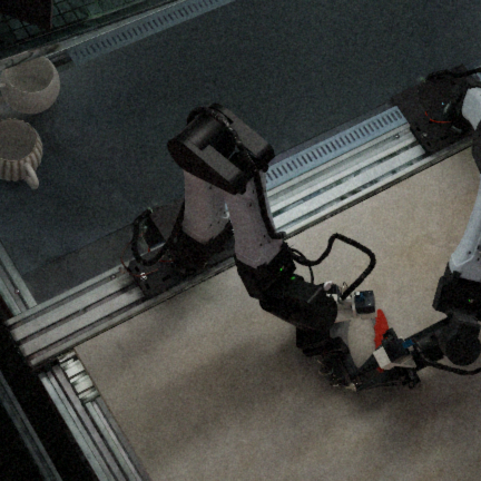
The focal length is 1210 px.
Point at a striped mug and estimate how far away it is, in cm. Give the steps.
Pixel: (8, 143)
Endpoints: (5, 179), (23, 121)
Apparent size = √((23 - 5)² + (179 - 121)²) = 61 px
Physical size ≈ 10.4 cm
Distance = focal length · physical size / apparent size = 1210 · 10.4 / 61 = 206.3 cm
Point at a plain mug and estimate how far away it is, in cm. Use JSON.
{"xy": [30, 78], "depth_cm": 213.7}
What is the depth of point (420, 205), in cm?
221.0
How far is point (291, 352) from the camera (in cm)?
203.5
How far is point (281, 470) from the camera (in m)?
1.945
